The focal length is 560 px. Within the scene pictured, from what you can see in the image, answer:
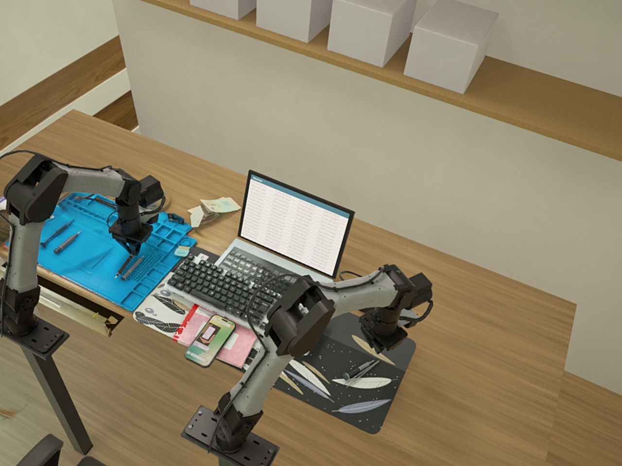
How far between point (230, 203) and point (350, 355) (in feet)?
2.104

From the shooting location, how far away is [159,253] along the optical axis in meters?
1.626

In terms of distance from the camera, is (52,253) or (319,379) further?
(52,253)

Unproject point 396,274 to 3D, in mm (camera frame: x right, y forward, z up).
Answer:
(177, 1157, -86)

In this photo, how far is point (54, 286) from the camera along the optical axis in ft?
5.340

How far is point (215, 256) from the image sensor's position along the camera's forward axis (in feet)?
5.371

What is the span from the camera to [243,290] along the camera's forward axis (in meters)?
1.504

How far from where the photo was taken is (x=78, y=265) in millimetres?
1568

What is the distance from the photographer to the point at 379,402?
1.366 metres

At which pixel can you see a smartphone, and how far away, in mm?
[208, 342], 1414 mm

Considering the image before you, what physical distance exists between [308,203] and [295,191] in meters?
0.047

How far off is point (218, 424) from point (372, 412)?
38.4 cm

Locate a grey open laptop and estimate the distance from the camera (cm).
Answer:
[276,208], 156.2 cm

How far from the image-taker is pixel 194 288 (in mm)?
1502

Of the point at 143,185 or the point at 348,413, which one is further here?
the point at 143,185

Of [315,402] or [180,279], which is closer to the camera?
[315,402]

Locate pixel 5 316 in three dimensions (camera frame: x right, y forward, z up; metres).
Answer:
(-0.731, 1.343, -0.200)

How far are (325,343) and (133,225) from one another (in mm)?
595

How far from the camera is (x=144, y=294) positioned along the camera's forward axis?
4.998 feet
